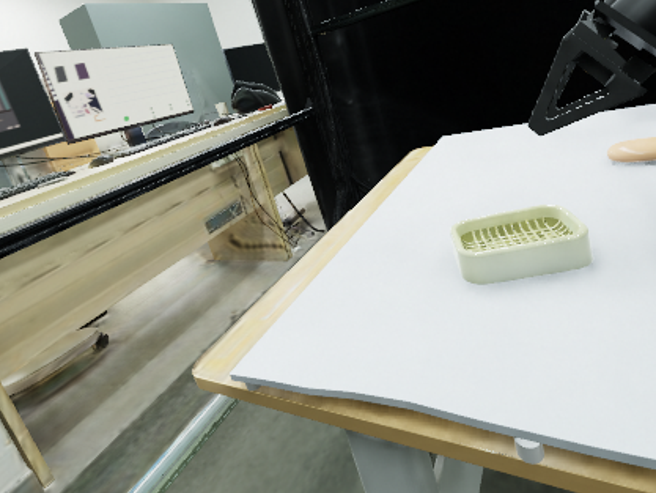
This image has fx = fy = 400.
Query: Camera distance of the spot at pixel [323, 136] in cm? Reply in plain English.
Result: The camera depth at the spot at pixel [323, 136] is 175.9 cm.
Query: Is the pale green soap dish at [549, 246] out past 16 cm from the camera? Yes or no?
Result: Yes.
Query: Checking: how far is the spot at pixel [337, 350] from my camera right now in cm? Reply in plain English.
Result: Along the camera's viewing axis, the spot at pixel [337, 350] is 38.8 cm out.
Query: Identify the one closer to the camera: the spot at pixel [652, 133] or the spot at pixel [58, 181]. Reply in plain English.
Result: Comparing how far the spot at pixel [652, 133] and the spot at pixel [58, 181] are from the camera, the nearer is the spot at pixel [652, 133].
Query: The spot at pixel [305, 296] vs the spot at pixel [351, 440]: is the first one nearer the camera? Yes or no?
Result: No.
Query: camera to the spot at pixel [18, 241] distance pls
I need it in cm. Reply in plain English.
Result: The estimated depth of the spot at pixel [18, 241] from the camera is 85.2 cm.
